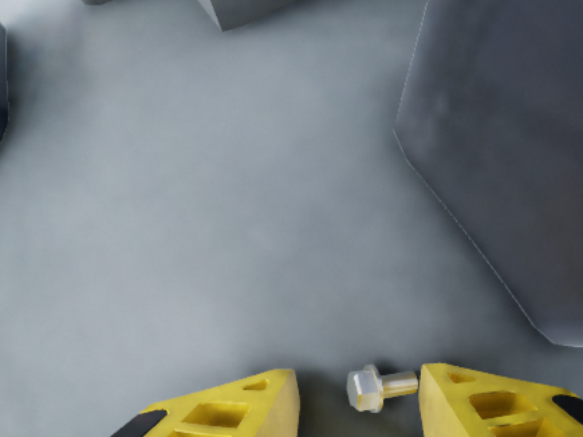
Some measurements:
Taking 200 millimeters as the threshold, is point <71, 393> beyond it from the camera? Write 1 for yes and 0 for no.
0
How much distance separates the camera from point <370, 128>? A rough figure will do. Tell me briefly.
The z-distance from the camera to point <370, 128> is 11 centimeters.
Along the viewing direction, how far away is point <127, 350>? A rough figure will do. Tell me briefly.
Measured from the camera, point <127, 350> is 10 centimeters away.
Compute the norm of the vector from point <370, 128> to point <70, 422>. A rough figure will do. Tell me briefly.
Between point <370, 128> and point <70, 422>, the distance is 14 centimeters.
